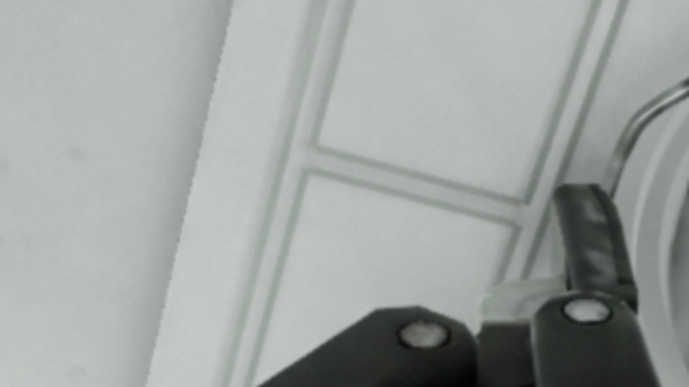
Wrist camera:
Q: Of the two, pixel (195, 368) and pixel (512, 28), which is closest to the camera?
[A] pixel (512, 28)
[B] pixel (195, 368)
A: [A] pixel (512, 28)
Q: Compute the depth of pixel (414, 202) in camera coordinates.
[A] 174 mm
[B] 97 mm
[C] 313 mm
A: [A] 174 mm
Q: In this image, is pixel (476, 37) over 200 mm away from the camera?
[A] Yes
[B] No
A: [B] No
